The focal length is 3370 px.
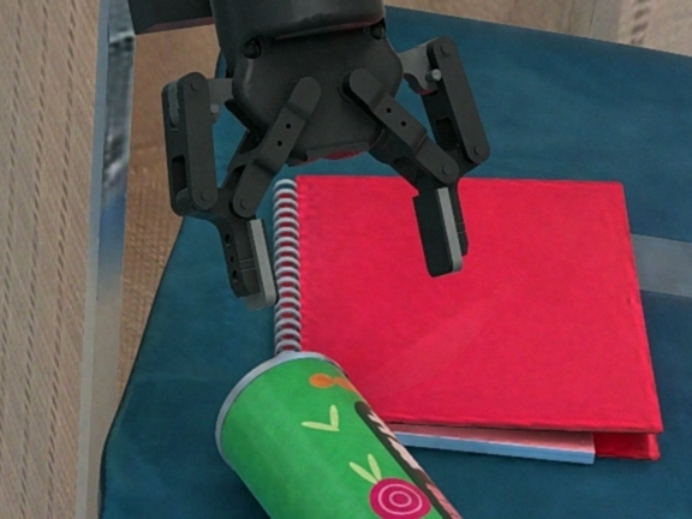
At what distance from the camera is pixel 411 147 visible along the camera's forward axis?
4.873 ft

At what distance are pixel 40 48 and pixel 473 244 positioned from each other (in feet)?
1.380

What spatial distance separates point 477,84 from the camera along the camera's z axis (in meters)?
1.878

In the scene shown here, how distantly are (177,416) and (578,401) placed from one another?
191 mm

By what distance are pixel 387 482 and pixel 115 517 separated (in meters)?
0.141

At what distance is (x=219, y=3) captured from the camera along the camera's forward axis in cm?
147.2

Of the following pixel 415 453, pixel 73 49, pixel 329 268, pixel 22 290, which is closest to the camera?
pixel 415 453

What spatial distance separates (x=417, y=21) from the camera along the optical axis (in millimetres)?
1932

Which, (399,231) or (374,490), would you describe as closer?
(374,490)

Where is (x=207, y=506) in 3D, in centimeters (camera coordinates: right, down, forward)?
(-6.3, 11.2, 153.0)

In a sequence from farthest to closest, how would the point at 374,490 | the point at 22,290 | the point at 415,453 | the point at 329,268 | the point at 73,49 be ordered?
the point at 22,290, the point at 73,49, the point at 329,268, the point at 415,453, the point at 374,490

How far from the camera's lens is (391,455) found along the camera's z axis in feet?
4.810

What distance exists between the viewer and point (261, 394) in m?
1.505

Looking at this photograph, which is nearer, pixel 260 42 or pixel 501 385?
pixel 260 42

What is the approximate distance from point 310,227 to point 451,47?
0.235m

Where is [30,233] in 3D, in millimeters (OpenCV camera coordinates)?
(-197, -16, 2103)

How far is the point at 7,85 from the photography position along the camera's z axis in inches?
83.84

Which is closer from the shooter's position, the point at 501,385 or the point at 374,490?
the point at 374,490

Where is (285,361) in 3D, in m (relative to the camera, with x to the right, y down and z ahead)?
(-0.027, 0.046, 1.515)

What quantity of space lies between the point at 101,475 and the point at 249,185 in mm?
177

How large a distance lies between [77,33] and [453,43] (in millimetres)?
460

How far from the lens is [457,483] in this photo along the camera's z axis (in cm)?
156.5

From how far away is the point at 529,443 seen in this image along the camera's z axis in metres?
1.584
